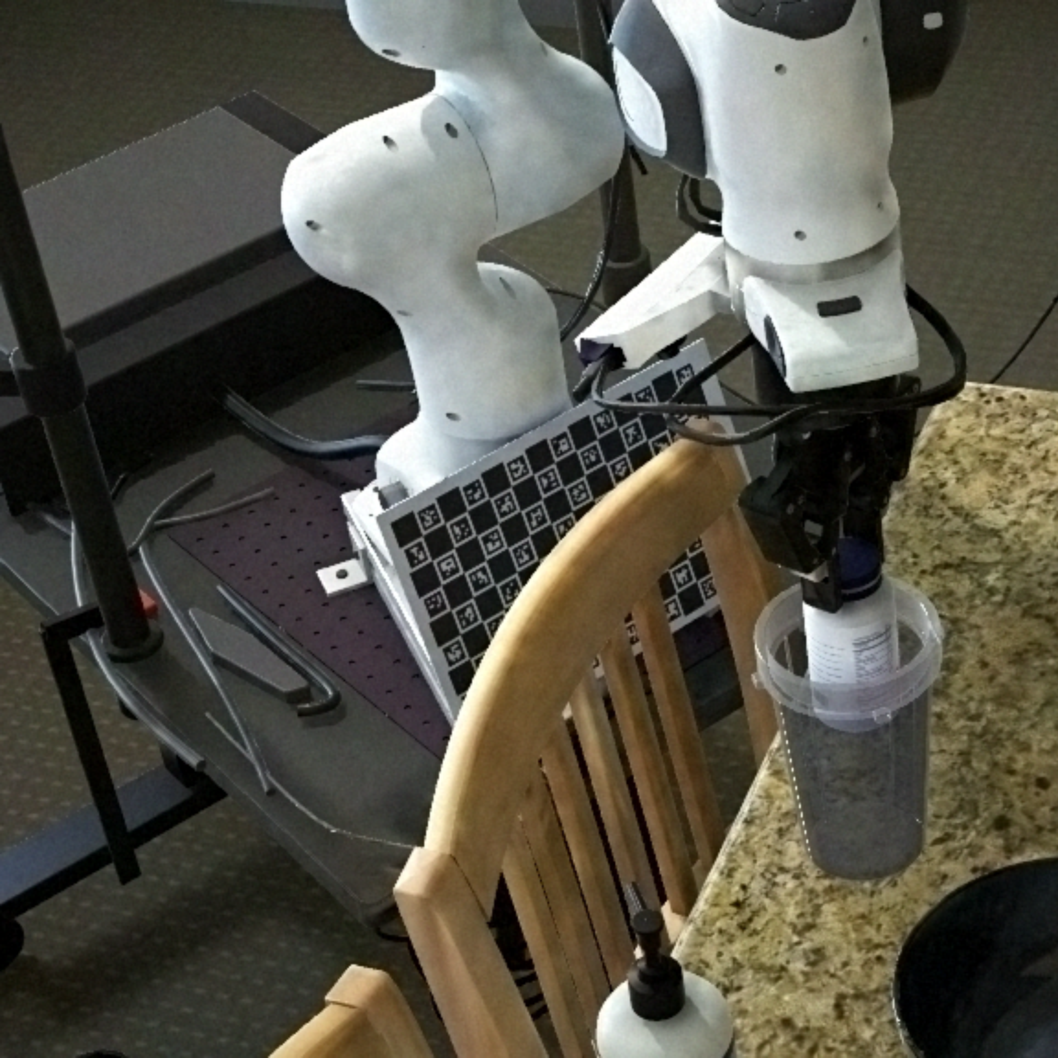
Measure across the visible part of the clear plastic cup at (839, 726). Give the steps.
Real span: about 8.7 cm
Endpoints: (777, 722), (931, 733)
Apparent span = sqrt((931 - 777)^2 + (733 - 722)^2) = 154 px
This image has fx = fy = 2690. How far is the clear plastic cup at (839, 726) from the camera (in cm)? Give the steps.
Depth = focal length * real span / apparent span = 2690 * 8.7 / 154 = 152.0 cm
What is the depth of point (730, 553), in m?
1.851
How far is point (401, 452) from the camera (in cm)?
205.8
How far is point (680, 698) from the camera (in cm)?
182.6
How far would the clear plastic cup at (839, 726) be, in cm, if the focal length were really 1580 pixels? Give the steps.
Depth = focal length * real span / apparent span = 1580 * 8.7 / 154 = 89.3 cm
